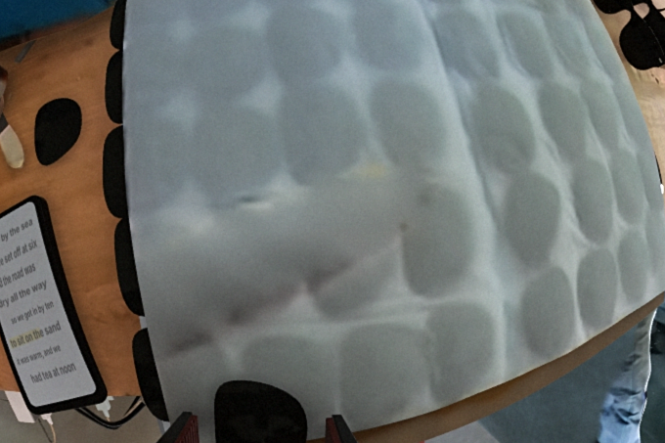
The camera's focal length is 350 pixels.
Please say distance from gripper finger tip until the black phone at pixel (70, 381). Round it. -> 16 centimeters
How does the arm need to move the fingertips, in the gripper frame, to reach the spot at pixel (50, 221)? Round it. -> left by 16 centimeters / up by 11 centimeters / forward by 6 centimeters
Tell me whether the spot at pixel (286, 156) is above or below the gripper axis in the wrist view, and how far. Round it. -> up by 14 centimeters
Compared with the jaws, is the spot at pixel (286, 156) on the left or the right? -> right
